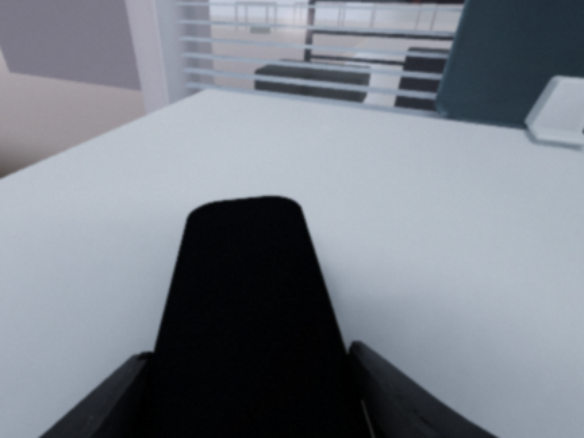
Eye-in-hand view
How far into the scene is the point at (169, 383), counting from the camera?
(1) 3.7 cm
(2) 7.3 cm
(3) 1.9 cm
(2)
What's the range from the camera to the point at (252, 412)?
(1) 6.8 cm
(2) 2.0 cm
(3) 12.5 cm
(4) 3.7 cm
(1)
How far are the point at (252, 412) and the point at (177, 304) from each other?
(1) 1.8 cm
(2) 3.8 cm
(2)
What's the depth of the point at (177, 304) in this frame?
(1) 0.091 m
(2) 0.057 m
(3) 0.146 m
(1)
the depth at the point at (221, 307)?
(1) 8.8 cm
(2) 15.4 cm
(1)
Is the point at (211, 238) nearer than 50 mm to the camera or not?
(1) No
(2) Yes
(1)
